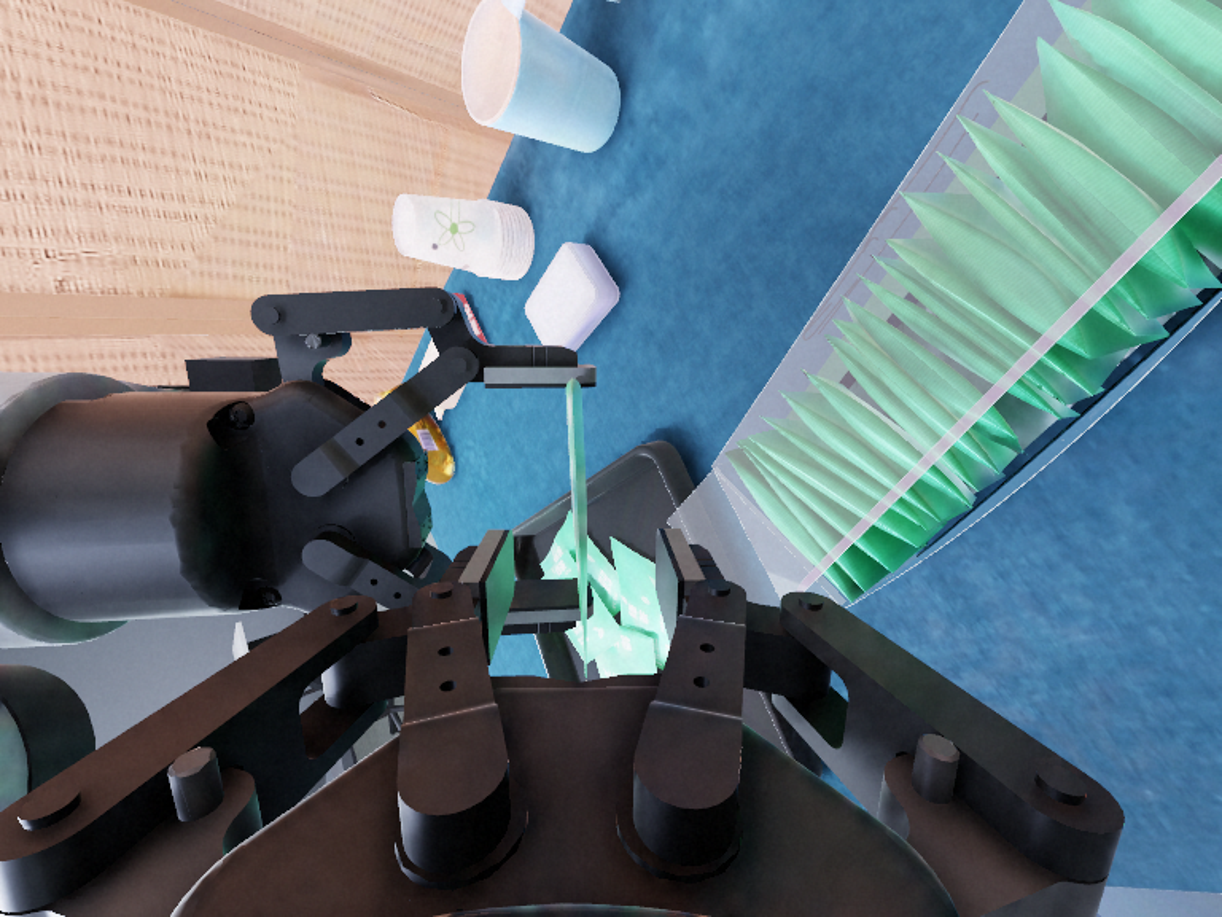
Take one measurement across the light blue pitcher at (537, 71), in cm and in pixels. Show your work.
Physical span ≈ 12.2 cm
Opposite edges: (463, 52), (620, 94)
Span in pixels = sqrt((620 - 463)^2 + (94 - 52)^2) = 163 px
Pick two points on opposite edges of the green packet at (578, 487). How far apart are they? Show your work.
Physical span ≈ 8.6 cm
Opposite edges: (573, 379), (587, 668)
Span in pixels = sqrt((587 - 573)^2 + (668 - 379)^2) = 289 px
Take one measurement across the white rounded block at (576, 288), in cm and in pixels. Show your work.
Physical span ≈ 8.9 cm
Opposite edges: (537, 334), (600, 261)
Span in pixels = sqrt((600 - 537)^2 + (334 - 261)^2) = 96 px
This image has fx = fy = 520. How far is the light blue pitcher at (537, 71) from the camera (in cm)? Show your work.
Depth = focal length * physical span / span in pixels = 520 * 12.2 / 163 = 38.9 cm
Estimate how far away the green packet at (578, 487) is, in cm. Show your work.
Depth = focal length * physical span / span in pixels = 520 * 8.6 / 289 = 15.5 cm
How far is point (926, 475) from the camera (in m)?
0.219
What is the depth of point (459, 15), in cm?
95.3
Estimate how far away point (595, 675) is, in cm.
55.5
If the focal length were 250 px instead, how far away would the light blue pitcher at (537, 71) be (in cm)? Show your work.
Depth = focal length * physical span / span in pixels = 250 * 12.2 / 163 = 18.7 cm
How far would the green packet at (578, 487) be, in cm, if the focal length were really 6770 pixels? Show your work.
Depth = focal length * physical span / span in pixels = 6770 * 8.6 / 289 = 201.5 cm
